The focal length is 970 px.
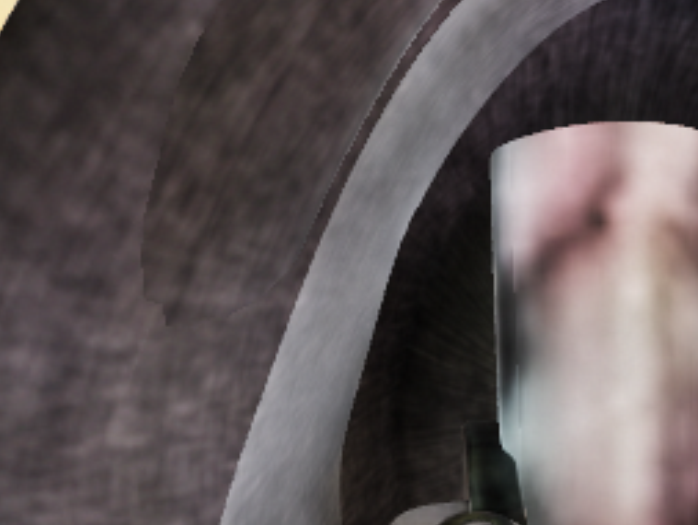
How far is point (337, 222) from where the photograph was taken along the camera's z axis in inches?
5.99

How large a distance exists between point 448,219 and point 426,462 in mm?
62

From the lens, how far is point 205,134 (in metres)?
0.124

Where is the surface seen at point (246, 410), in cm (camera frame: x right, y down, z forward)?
(-1.5, 2.3, 14.8)

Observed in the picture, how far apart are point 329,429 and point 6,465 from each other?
0.306 feet

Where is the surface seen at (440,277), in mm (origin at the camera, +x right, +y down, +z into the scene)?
(23, 4, 239)

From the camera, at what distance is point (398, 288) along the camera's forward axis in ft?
0.767

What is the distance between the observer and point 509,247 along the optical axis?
150 millimetres

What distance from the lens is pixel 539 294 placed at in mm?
145

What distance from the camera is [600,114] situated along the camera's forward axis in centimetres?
21.2

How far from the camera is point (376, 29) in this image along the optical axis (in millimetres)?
133

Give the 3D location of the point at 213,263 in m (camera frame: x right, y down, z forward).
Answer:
(-0.018, 0.000, 0.133)

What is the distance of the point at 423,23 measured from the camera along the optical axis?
0.462 feet

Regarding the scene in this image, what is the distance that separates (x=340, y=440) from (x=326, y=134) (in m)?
0.106

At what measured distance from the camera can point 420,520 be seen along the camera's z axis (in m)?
0.133

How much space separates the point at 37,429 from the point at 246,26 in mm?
57

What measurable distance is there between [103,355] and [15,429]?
0.014 metres

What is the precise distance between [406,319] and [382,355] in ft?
0.038
